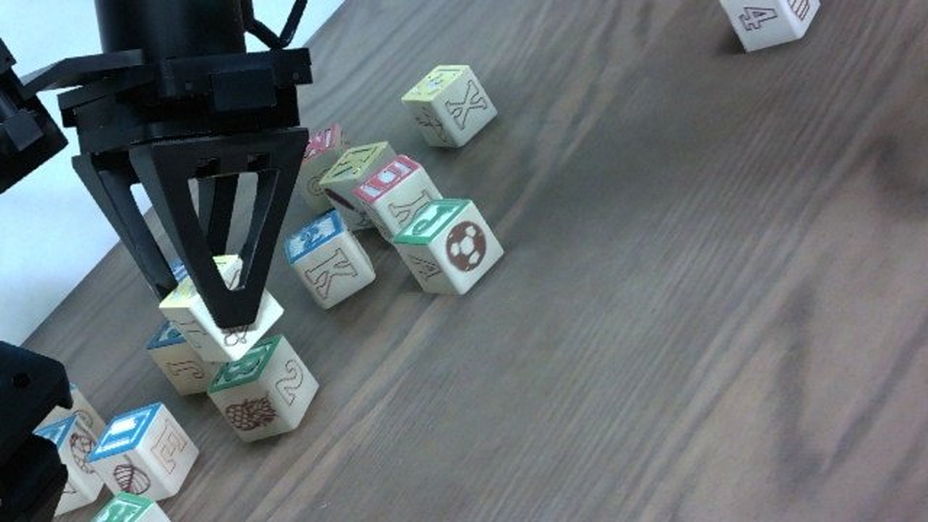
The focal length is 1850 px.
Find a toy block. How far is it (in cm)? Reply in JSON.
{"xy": [332, 277], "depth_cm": 86.2}
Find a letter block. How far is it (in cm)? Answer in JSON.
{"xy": [250, 383], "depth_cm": 77.8}
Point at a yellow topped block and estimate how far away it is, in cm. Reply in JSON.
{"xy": [183, 297], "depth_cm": 72.1}
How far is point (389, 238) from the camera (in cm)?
88.5
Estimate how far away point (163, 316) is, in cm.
97.2
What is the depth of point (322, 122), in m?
1.086
